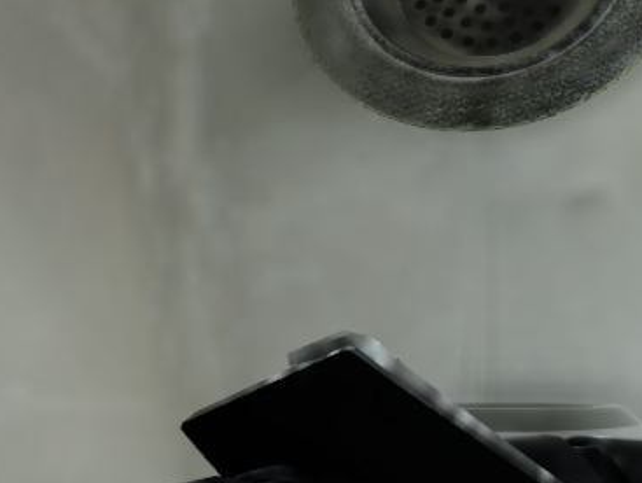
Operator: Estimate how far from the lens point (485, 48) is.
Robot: approx. 7.5 inches
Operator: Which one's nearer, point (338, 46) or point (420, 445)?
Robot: point (420, 445)
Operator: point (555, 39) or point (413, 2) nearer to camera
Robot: point (555, 39)
